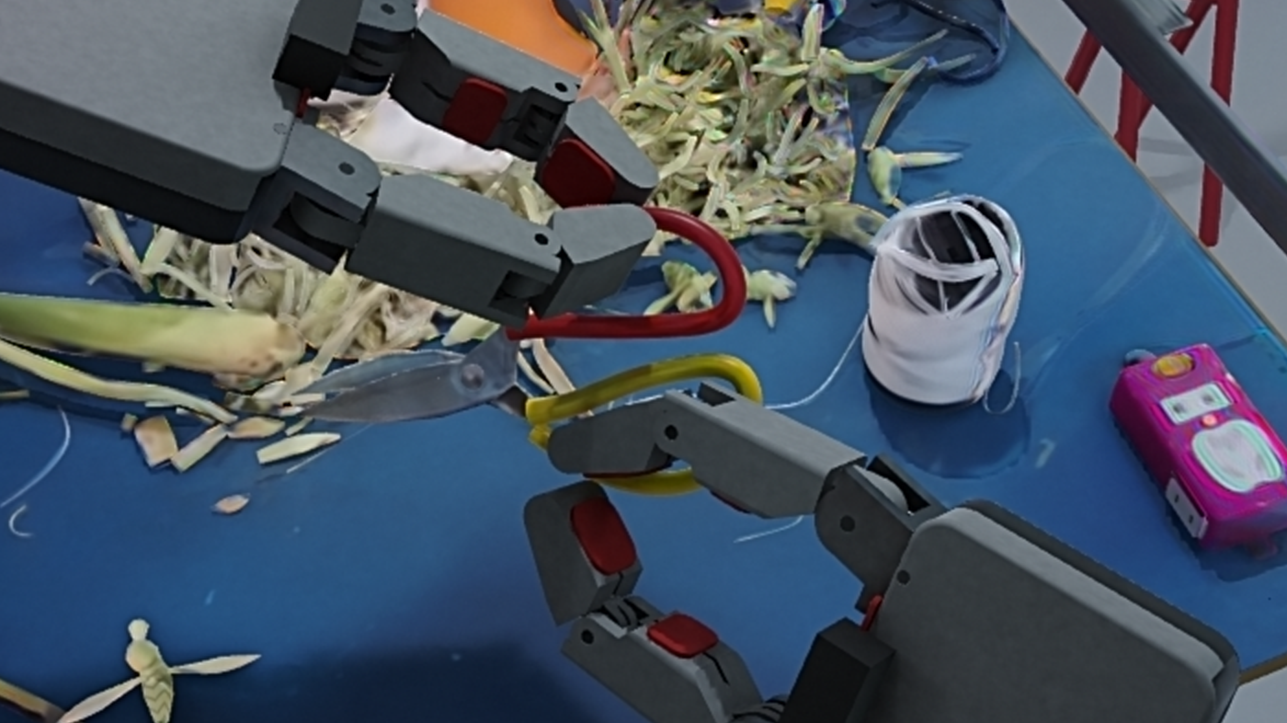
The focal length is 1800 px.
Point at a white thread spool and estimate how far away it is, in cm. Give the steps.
Pixel: (947, 289)
Endpoints: (934, 413), (952, 195)
Span in the image = sqrt((952 - 934)^2 + (413 - 195)^2) = 219 px
Actual span: about 11.4 cm
Depth = focal length * actual span / span in the image = 1800 * 11.4 / 219 = 93.7 cm
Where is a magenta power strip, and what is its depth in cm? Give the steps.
Pixel: (1256, 499)
Endpoints: (1134, 351), (1269, 533)
Span in the image = sqrt((1269 - 1134)^2 + (533 - 351)^2) = 227 px
Actual span: about 11.6 cm
Depth = focal length * actual span / span in the image = 1800 * 11.6 / 227 = 92.0 cm
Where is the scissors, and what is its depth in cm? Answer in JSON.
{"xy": [361, 385], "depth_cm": 77.2}
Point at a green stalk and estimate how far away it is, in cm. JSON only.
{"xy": [135, 333], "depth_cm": 94.7}
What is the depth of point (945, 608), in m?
0.62
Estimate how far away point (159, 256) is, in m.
0.99
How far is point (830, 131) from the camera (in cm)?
106.8
